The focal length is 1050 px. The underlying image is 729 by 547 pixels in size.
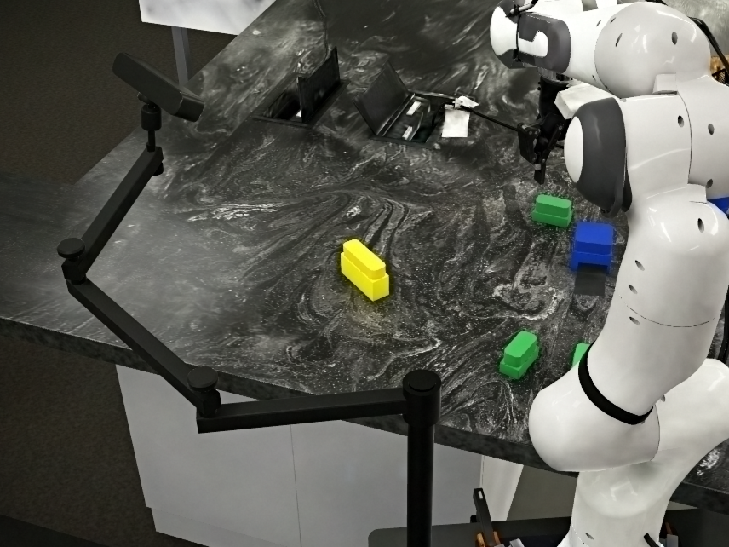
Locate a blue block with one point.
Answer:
(597, 245)

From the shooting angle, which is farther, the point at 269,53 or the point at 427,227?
the point at 269,53

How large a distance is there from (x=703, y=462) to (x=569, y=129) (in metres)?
0.562

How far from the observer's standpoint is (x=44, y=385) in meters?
2.978

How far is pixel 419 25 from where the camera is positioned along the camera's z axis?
2522 millimetres

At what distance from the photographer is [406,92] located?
7.312ft

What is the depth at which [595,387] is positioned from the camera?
1.139 m

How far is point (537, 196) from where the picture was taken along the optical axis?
1906 mm

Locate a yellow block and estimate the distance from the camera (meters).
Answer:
(377,280), 1.653 meters

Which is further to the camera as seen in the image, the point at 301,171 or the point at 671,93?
the point at 301,171

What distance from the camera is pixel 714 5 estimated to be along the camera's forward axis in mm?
2581

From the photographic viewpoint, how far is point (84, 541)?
253.3 cm

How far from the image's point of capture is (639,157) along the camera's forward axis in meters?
1.018

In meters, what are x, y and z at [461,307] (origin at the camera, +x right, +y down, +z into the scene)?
(0.153, 0.053, 1.655)

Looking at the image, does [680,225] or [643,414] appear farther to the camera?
[643,414]

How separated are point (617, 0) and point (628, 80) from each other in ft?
1.119

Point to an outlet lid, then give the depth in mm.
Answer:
[384,95], 2160 mm

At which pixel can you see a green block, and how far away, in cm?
[548,208], 181.9 cm

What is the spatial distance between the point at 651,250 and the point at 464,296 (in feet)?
2.199

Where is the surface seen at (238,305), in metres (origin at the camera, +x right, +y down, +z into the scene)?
(-0.200, 0.051, 1.671)

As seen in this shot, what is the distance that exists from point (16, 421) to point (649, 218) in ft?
7.403
